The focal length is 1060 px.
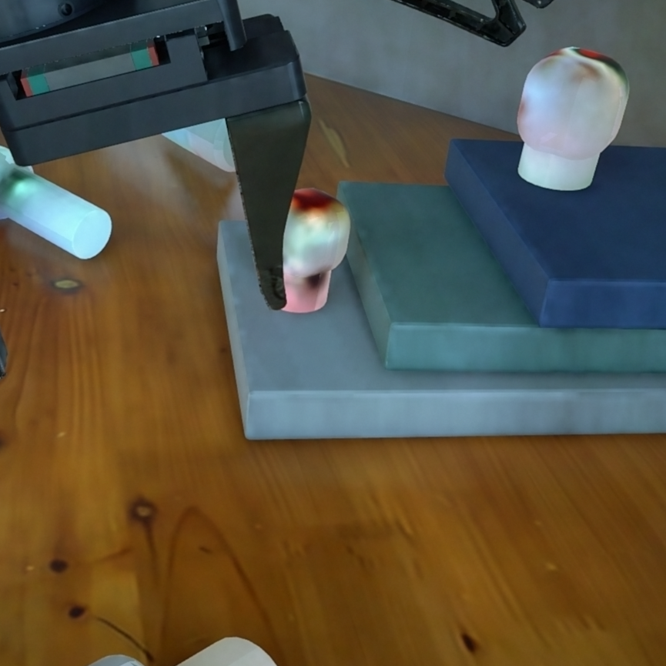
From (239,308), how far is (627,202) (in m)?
0.207

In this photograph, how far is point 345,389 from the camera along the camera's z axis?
1.506 ft

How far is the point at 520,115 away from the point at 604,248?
0.091m

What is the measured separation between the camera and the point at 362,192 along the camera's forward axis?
0.582m

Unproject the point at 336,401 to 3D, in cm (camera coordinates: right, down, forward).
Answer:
(0.2, 3.0, 45.8)

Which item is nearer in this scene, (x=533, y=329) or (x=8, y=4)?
(x=8, y=4)

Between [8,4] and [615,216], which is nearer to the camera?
[8,4]

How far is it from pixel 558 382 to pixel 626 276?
0.056m

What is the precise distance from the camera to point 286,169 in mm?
255

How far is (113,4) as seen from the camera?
0.231m

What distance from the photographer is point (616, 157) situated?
60.0 cm

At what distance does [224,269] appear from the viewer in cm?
55.7

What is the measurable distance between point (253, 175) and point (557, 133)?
30.9cm

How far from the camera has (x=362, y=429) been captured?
468mm

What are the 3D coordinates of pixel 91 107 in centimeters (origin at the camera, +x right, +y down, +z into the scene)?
(-5.3, -4.9, 23.1)

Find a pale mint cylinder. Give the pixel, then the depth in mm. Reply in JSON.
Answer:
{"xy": [20, 193], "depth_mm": 590}

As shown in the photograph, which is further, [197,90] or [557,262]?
[557,262]

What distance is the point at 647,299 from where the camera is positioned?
472 millimetres
